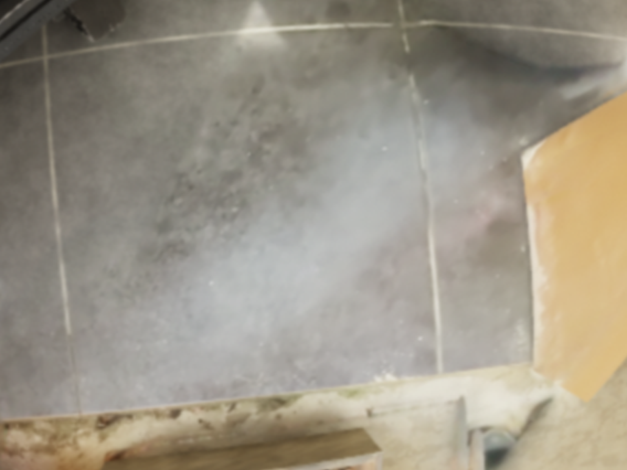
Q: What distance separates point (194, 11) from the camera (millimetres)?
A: 672mm
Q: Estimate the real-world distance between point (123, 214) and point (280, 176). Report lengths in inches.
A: 7.1in
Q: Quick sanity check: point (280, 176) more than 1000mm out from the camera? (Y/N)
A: N
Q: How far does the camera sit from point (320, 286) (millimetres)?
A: 679mm
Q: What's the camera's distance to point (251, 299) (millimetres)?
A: 666mm
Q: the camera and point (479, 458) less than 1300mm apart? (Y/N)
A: Y
